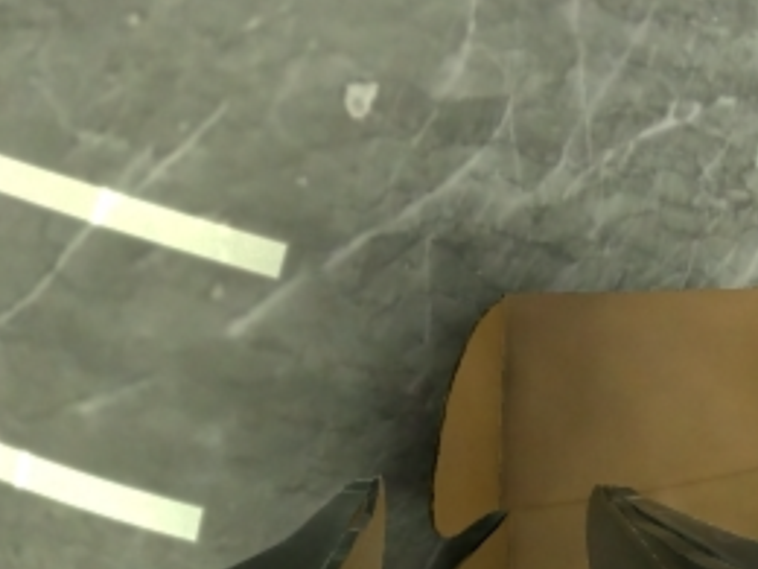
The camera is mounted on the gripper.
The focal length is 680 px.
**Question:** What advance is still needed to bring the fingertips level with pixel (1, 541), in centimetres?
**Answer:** about 1.0 cm

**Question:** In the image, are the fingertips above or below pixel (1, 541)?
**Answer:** above

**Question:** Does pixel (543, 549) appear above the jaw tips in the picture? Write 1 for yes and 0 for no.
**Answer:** 0

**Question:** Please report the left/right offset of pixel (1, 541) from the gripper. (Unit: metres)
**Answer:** 0.119 m left

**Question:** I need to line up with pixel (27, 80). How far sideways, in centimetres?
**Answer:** 11.3 cm left

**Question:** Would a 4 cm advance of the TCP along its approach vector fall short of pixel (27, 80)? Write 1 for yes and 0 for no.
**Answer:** 1

